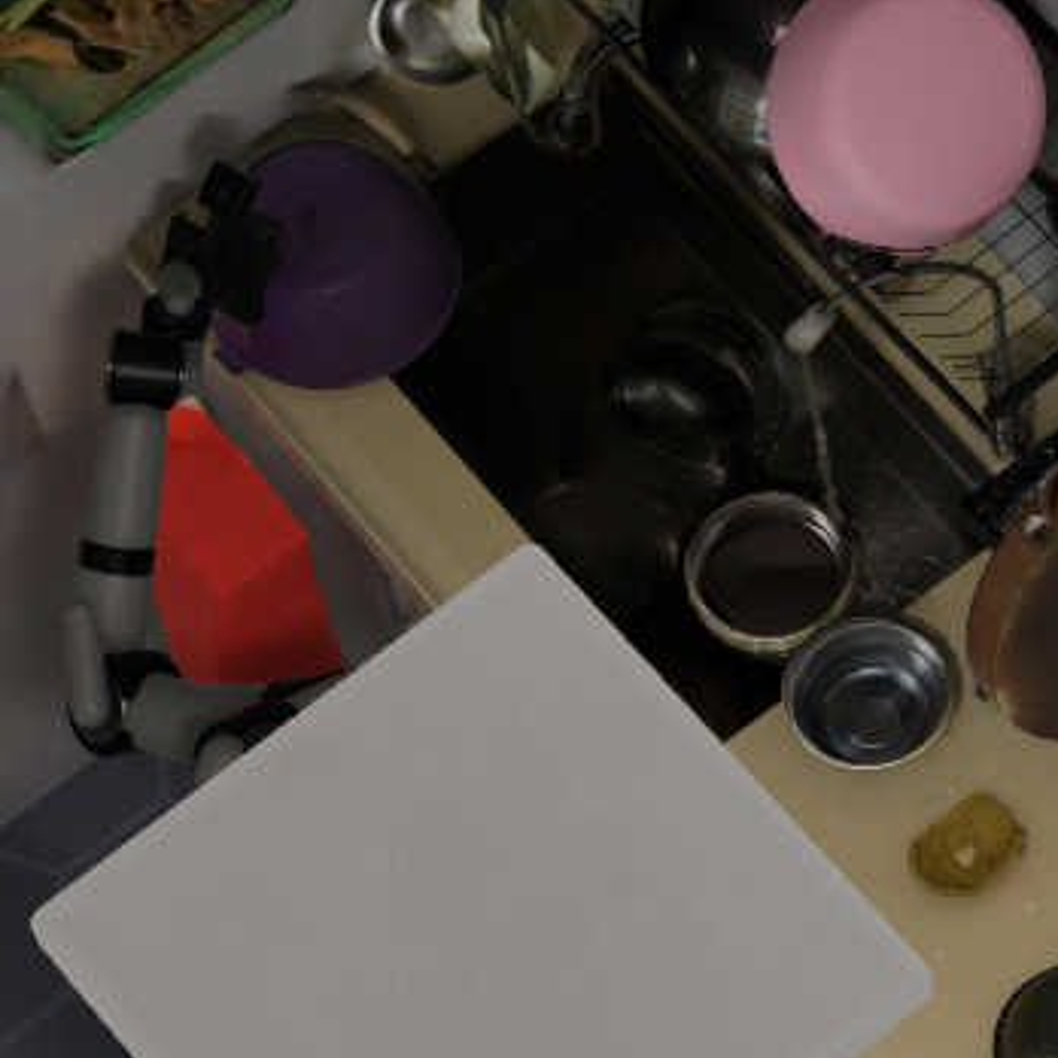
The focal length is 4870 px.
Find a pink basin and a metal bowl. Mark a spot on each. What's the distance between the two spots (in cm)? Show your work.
Pink basin: pixel (907, 168), depth ≈ 379.7 cm
Metal bowl: pixel (898, 709), depth ≈ 420.6 cm
Gap across the image ≈ 42.9 cm
Depth gap = 420.6 - 379.7 = 40.9 cm
Total distance = √(gap across the image² + depth gap²) = √(42.9² + 40.9²) = 59.3 cm
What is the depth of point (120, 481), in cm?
409.2
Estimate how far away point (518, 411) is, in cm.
460.4
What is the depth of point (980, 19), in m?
3.82
